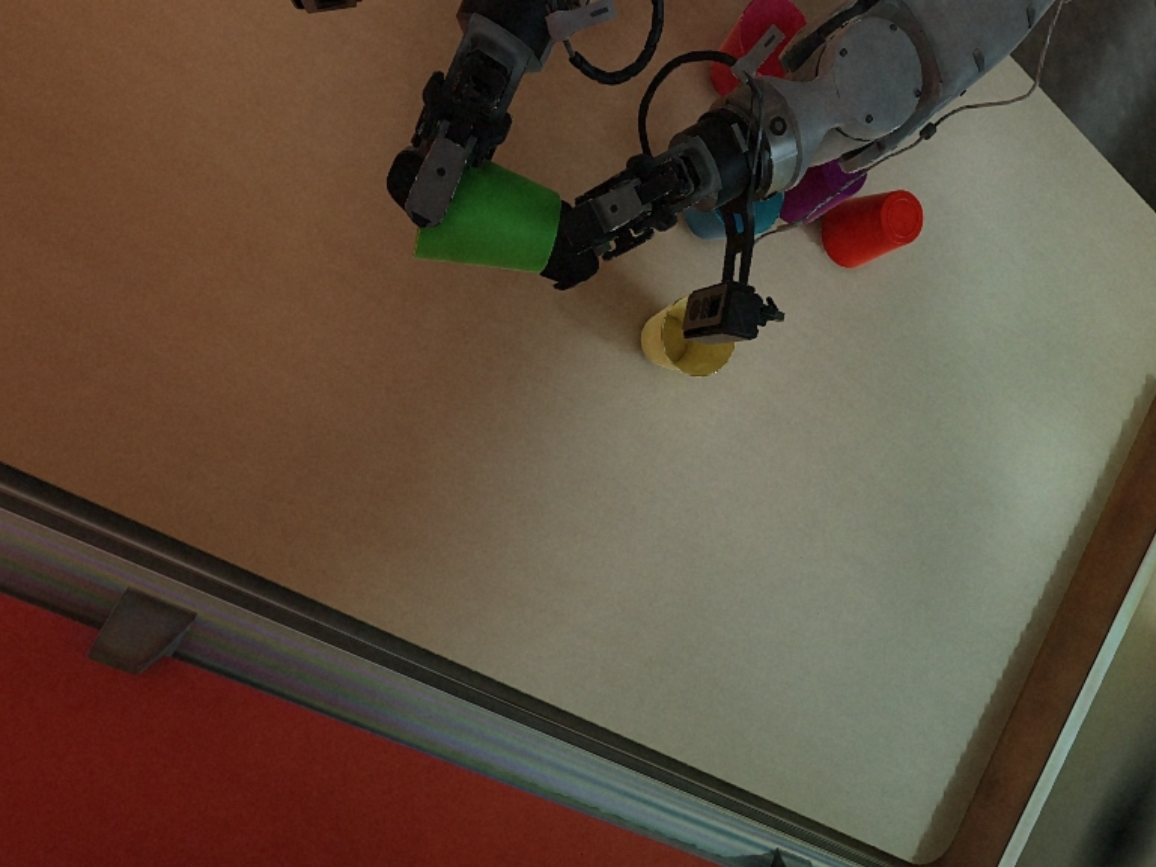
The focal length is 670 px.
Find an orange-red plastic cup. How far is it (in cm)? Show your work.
Pixel: (869, 228)
Endpoints: (859, 197), (885, 254)
Size in the image = sqrt((885 - 859)**2 + (254 - 197)**2) = 63 px
Actual size ~ 6.4 cm
Depth = focal length * actual size / size in the image = 670 * 6.4 / 63 = 68.1 cm
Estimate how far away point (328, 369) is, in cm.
58.9
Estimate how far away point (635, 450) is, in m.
0.686
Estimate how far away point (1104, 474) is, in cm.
90.1
